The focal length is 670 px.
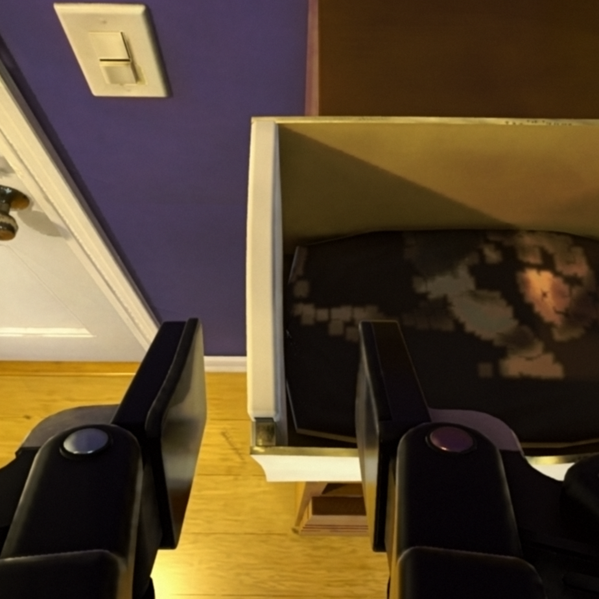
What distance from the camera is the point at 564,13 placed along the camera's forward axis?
11.50 inches

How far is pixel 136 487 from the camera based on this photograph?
7.3cm

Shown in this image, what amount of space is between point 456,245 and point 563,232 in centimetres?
3.9

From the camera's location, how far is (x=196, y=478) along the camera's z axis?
1659mm

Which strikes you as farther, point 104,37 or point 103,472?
point 104,37

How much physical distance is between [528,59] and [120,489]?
27.2 centimetres

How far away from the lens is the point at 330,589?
157.3 centimetres

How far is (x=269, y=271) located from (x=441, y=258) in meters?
0.088

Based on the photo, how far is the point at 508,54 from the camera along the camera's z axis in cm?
28.4

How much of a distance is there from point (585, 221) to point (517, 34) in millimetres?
109

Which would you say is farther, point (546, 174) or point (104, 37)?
point (104, 37)

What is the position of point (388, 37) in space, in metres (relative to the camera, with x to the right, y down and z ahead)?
(0.038, -0.112, 0.286)

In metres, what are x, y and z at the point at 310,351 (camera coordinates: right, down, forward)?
(0.004, 0.017, 0.215)

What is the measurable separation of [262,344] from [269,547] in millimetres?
1570

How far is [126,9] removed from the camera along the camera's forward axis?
1.920ft

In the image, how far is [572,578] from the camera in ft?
0.235

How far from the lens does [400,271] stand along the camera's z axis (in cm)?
22.4

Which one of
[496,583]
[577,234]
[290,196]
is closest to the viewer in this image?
[496,583]

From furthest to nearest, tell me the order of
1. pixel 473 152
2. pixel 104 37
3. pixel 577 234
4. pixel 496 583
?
pixel 104 37 > pixel 577 234 > pixel 473 152 > pixel 496 583

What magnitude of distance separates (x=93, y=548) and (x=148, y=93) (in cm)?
68.9

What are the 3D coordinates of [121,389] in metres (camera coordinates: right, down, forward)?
(-0.464, 0.234, 1.735)

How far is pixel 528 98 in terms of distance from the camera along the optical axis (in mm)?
276
